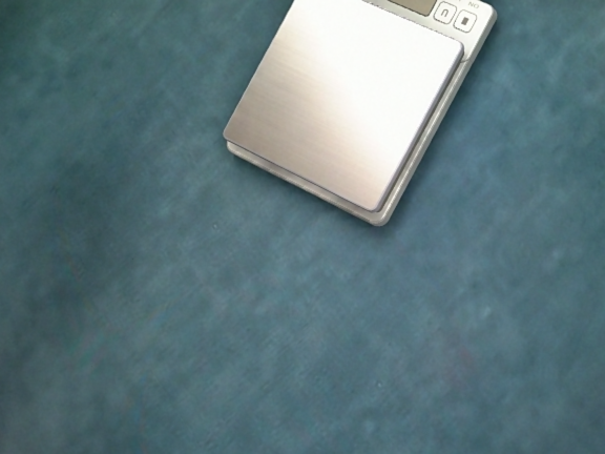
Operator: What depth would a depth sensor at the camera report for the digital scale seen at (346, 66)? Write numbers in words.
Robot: Eighty-five centimetres
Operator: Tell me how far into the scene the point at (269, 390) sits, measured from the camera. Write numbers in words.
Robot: Eighty-four centimetres
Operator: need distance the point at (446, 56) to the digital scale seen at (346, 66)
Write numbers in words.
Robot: Six centimetres
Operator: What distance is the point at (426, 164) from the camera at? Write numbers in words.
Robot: Eighty-four centimetres
